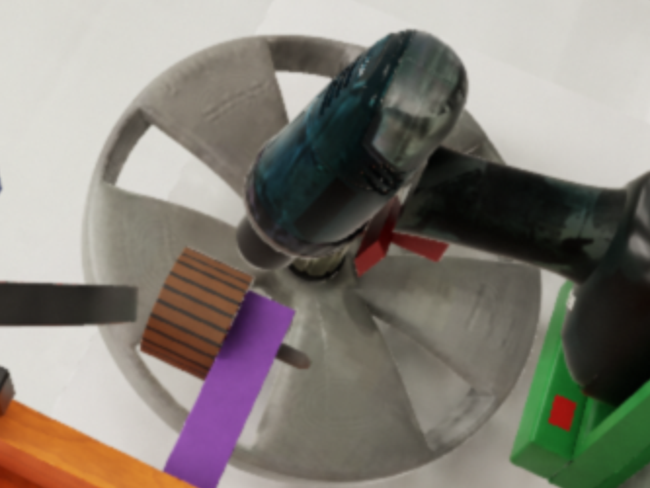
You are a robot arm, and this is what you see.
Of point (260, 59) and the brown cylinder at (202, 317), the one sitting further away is point (260, 59).
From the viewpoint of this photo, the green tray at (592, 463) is 46.0 centimeters away.
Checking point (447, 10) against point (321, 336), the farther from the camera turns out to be point (447, 10).
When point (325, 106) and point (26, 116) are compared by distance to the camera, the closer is point (325, 106).
